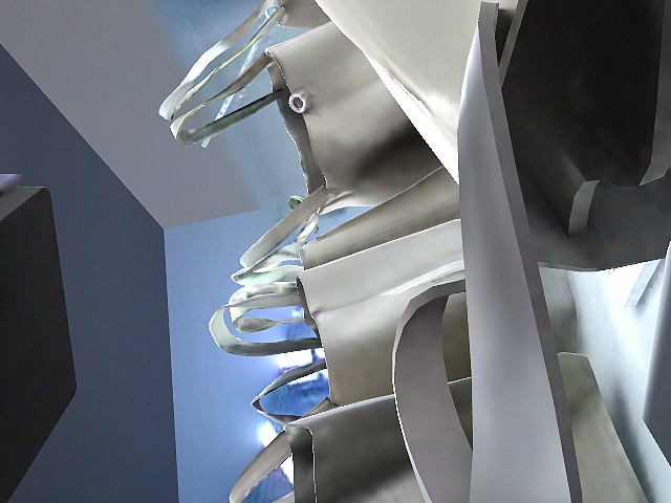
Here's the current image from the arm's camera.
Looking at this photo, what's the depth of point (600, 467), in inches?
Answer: 21.9 in.
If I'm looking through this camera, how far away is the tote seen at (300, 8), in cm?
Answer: 96.5 cm.
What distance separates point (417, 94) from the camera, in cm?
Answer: 22.7 cm.
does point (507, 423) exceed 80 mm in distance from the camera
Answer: Yes.
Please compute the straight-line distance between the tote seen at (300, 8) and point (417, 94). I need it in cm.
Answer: 78.6 cm.
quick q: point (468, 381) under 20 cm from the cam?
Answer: No.
